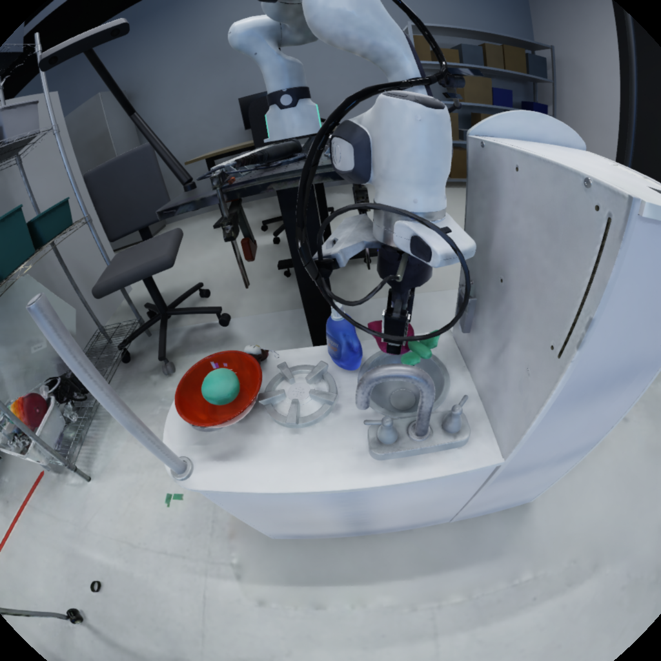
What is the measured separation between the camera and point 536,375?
0.932 ft

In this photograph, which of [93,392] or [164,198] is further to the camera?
[164,198]

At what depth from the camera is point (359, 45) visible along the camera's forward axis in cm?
27.9

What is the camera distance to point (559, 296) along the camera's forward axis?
22.8 centimetres

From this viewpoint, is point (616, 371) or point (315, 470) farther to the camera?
point (315, 470)

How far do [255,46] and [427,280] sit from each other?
0.726 meters

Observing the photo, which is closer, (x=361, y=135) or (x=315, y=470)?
(x=361, y=135)

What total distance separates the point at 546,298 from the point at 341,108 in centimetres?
30.5

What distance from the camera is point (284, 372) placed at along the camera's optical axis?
1.747 ft

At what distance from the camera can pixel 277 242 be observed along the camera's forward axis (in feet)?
6.888

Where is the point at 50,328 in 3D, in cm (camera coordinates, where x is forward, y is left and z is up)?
(20.2, 27.3, 0.2)

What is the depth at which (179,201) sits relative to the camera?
21.60 inches

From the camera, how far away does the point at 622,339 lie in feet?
0.664

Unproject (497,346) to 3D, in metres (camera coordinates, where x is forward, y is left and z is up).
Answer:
(0.382, -0.237, -0.023)

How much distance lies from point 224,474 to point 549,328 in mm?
482

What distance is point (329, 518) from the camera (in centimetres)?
51.0

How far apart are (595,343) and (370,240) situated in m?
0.276
